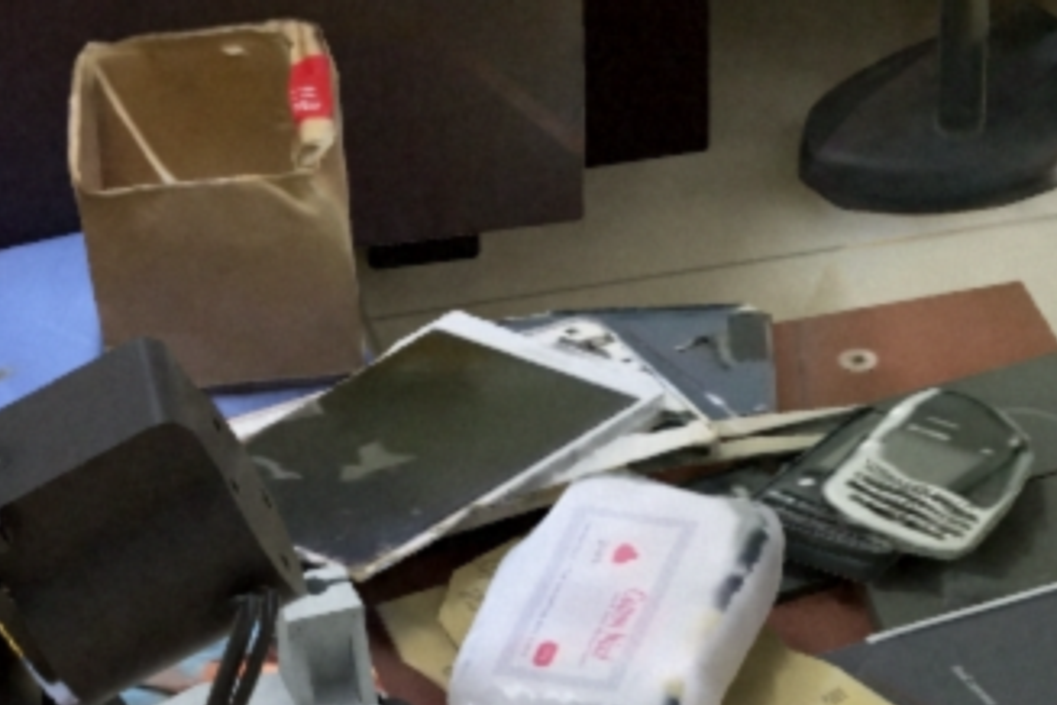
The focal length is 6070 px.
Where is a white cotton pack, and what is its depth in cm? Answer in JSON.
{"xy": [576, 664], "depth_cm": 205.1}
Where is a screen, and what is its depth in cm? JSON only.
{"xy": [408, 425], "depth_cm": 222.0}
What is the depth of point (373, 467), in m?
2.197
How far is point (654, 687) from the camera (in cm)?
204.0
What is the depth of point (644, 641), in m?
2.056
